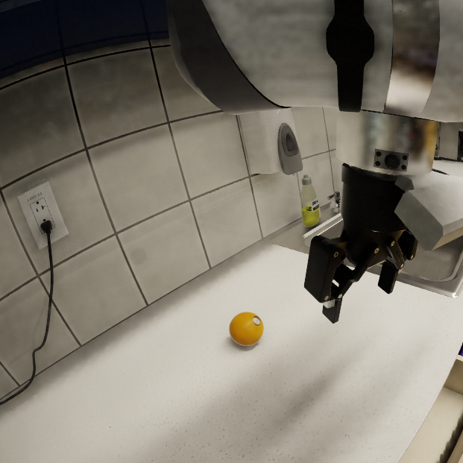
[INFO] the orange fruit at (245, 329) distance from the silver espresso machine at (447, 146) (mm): 1807
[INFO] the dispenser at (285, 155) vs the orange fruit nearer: orange fruit
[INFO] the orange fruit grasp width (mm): 61
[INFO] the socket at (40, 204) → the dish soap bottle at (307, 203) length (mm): 714
